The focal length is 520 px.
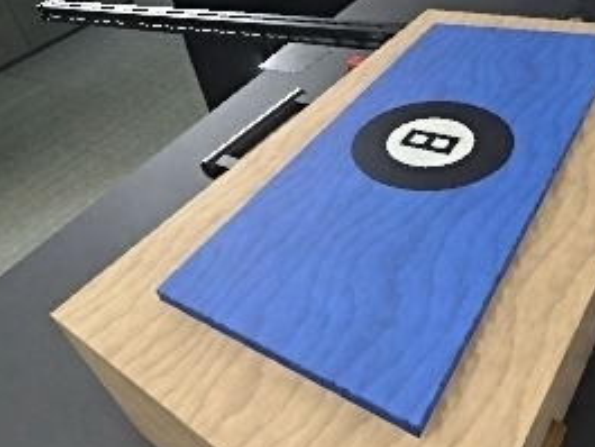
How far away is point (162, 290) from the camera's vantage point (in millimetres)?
154

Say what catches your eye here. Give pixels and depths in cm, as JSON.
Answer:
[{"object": "flat lid", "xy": [367, 284], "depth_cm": 14.1}]

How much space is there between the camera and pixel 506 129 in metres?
0.18

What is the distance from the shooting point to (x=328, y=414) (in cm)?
12.1

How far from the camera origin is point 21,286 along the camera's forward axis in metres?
0.29

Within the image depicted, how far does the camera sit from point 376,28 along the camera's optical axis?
1.400ft

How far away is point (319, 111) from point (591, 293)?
0.428ft

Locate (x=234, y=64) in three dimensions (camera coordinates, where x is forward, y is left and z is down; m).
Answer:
(0.864, 0.106, -0.268)

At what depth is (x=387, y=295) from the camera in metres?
0.14

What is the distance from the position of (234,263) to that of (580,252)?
0.10 m

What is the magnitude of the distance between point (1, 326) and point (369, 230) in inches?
8.50

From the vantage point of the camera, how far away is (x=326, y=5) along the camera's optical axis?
687mm

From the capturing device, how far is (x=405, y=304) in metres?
0.13

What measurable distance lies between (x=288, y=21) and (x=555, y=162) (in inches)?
14.76

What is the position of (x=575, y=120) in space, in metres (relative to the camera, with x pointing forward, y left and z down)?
(0.177, -0.095, -0.036)
